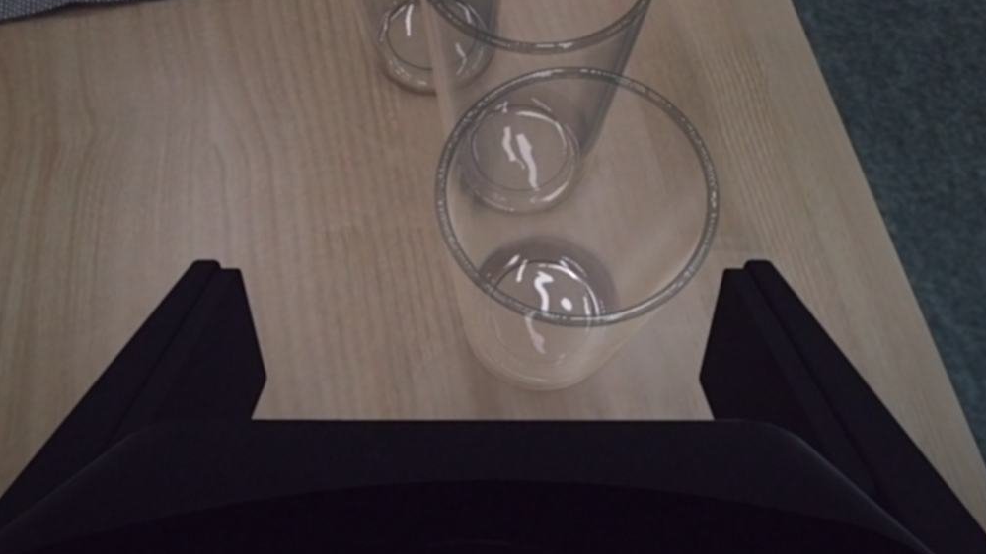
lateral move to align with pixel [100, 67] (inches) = left by 6.5
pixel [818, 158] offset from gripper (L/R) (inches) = right by 5.4
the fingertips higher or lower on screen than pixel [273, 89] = lower
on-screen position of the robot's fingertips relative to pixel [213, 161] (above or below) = below
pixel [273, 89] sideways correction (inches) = left by 3.6
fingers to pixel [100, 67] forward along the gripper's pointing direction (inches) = 8.2
